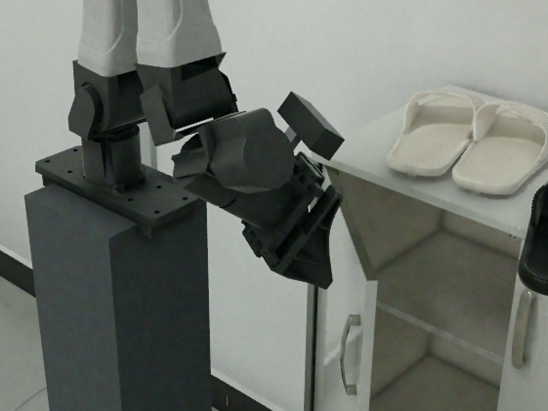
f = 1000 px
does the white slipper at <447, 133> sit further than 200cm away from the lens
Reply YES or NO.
NO
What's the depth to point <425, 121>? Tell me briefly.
Looks like 133cm.
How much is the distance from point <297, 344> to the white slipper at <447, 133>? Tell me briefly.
76cm
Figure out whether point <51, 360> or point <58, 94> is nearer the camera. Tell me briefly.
Point <51, 360>, I think.
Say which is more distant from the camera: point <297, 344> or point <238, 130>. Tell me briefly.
Point <297, 344> lies farther out.
